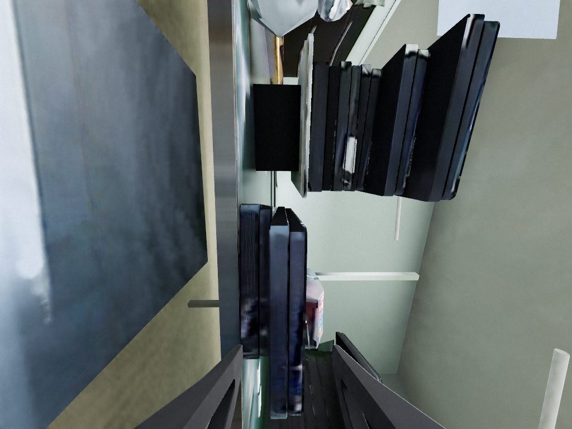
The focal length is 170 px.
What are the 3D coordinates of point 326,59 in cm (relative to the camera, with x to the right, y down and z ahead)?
(21.7, -82.9, 89.2)

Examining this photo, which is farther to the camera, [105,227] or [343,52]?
[343,52]

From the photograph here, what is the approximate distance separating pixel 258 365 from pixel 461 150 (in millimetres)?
418

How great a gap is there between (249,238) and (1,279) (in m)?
0.159

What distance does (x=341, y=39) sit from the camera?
769 millimetres

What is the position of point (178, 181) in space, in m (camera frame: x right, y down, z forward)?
(-0.187, -0.057, 0.289)

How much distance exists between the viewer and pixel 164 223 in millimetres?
255

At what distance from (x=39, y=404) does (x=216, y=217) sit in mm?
186

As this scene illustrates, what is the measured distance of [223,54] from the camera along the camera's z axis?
5.47 inches

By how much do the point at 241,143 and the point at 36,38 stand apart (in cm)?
15.6

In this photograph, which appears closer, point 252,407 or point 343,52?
point 252,407

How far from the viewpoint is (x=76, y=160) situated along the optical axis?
0.146m

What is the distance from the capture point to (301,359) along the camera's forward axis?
124 millimetres

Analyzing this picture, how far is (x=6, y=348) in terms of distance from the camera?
0.359 ft

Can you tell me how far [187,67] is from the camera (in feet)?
1.032

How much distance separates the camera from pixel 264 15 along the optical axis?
187 mm

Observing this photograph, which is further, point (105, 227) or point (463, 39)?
point (105, 227)
